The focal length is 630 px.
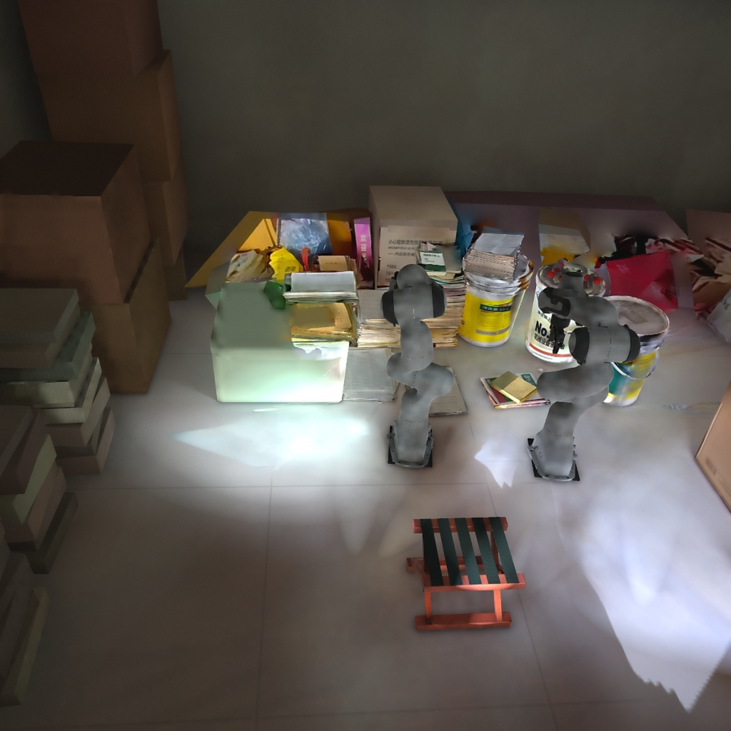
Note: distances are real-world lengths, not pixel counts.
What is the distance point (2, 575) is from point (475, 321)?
2132 millimetres

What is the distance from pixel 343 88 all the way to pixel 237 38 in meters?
0.541

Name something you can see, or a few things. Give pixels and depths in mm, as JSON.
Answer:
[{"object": "pale green storage box", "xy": [261, 348], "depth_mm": 2409}, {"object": "folding stool", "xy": [506, 572], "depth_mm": 1802}]

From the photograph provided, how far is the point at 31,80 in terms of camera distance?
277.4cm

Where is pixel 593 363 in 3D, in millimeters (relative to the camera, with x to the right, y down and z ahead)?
(726, -6, 2016)

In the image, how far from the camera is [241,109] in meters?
3.160

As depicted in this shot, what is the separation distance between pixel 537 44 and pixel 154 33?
5.848 ft

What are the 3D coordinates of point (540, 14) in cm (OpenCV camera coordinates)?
(82.7, -165.5, 298.8)

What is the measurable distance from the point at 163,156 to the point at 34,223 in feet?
2.557

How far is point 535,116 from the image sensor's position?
3.278 metres

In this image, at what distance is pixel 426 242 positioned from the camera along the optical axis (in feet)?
9.761

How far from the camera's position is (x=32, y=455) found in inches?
73.16

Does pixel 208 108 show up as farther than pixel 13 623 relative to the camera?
Yes

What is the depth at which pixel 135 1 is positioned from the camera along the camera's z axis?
2.505 meters

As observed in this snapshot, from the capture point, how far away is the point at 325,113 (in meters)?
3.198

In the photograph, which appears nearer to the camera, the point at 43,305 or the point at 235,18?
the point at 43,305

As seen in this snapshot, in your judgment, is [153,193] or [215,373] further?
[153,193]

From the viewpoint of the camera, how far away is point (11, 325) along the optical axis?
194.8 centimetres
